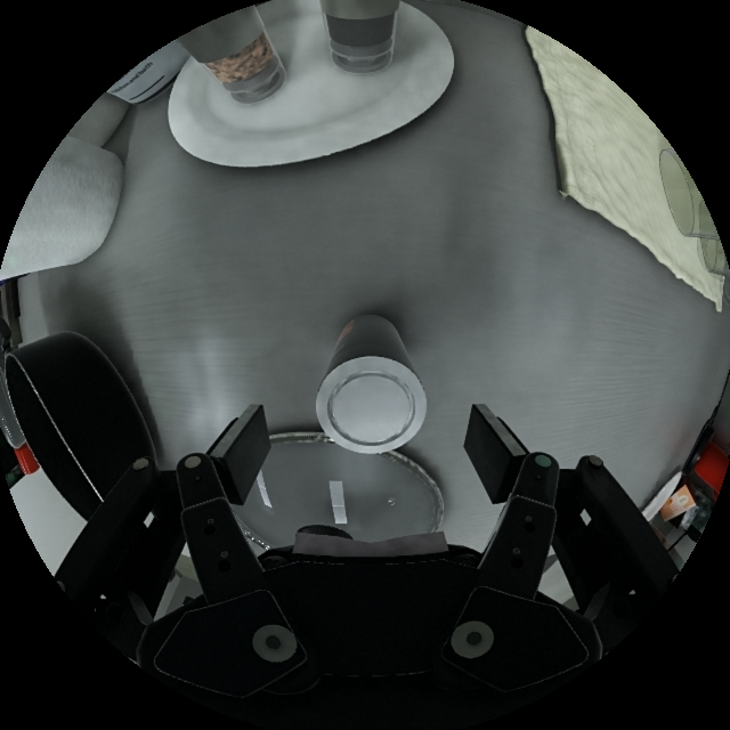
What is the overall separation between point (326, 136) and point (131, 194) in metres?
0.18

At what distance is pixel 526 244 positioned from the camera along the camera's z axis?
148mm

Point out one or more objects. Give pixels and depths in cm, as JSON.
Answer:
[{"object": "small spice jar", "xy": [367, 333], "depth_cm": 11.8}]

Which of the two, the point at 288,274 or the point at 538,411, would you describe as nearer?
the point at 288,274

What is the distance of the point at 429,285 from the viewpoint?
0.16m

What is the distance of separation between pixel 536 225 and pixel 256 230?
0.20m

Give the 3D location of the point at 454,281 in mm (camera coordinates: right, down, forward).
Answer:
(60, -56, 160)

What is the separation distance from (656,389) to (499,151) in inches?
14.26

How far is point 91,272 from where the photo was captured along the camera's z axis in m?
0.15

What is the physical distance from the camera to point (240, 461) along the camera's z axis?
0.247 ft

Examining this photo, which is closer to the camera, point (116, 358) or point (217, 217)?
point (217, 217)

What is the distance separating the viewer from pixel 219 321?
0.17m

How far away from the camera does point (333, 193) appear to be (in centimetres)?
14.0

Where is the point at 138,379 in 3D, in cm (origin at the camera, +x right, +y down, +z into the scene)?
(-22.6, 1.4, 19.0)

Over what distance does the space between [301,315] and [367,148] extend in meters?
0.12

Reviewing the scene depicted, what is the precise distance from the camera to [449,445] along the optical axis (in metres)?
0.21

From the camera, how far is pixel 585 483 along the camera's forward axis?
0.05 meters
